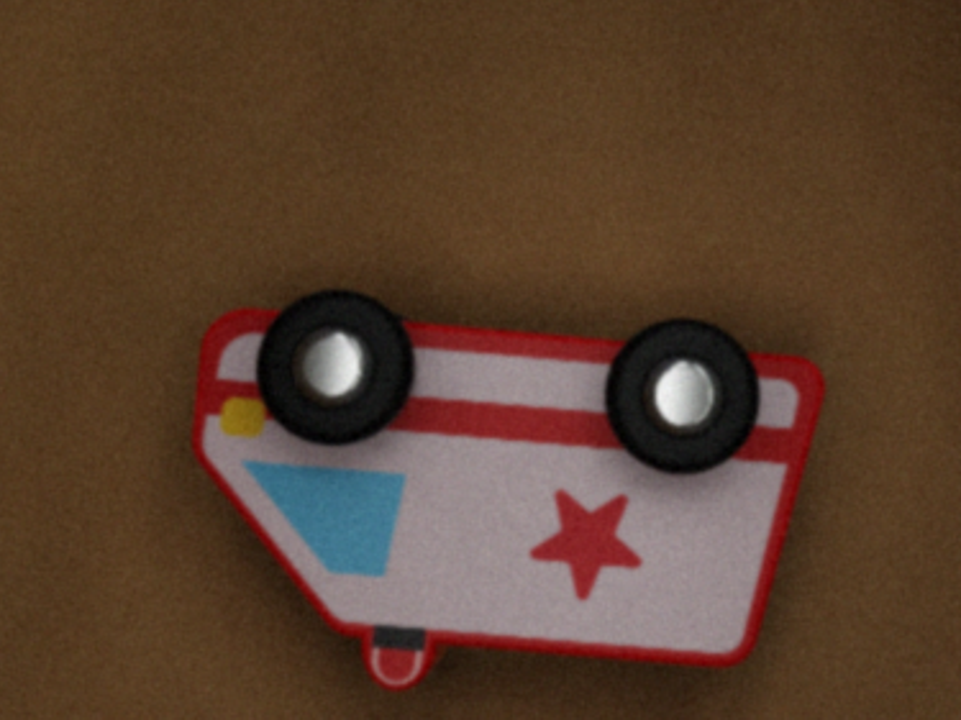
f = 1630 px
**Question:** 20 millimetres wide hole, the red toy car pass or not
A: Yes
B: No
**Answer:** B: No

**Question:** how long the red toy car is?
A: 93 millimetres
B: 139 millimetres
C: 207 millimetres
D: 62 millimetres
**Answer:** D: 62 millimetres

